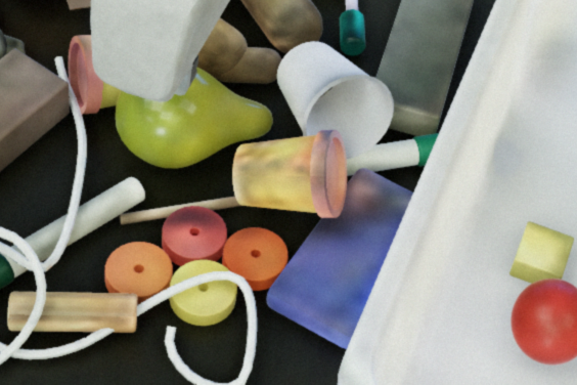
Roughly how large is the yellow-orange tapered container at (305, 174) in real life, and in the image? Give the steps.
Real size ~ 6.7 cm
Edges: (232, 174), (346, 174)
Size in the image = 346 - 232 = 114 px
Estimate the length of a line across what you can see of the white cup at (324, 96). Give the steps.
Real size ~ 7.7 cm
Edges: (279, 65), (382, 136)
Size in the image = sqrt((382 - 279)**2 + (136 - 65)**2) = 125 px
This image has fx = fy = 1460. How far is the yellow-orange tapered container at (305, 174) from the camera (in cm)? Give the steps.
Distance from the camera = focal length * real size / size in the image = 1460 * 6.7 / 114 = 85.8 cm
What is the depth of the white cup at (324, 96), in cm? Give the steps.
Distance from the camera = focal length * real size / size in the image = 1460 * 7.7 / 125 = 89.9 cm
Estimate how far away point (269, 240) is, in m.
0.811
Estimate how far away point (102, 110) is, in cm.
87.0
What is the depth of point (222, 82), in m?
0.898
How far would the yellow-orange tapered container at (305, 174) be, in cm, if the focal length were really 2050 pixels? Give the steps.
Distance from the camera = focal length * real size / size in the image = 2050 * 6.7 / 114 = 120.5 cm
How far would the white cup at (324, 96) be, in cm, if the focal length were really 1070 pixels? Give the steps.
Distance from the camera = focal length * real size / size in the image = 1070 * 7.7 / 125 = 65.9 cm
